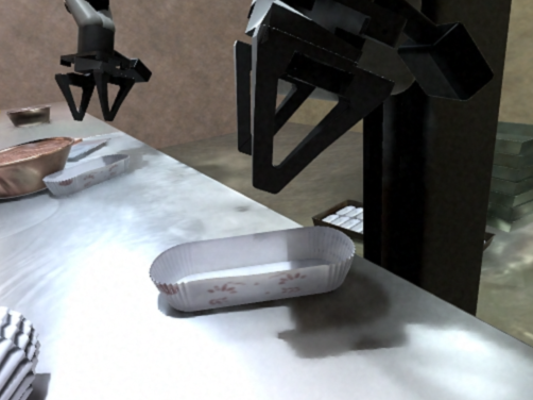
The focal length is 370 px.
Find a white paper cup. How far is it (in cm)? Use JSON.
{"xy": [311, 249], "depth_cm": 31.1}
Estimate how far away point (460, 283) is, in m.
0.472
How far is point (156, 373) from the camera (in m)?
0.215
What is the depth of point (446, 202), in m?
0.426
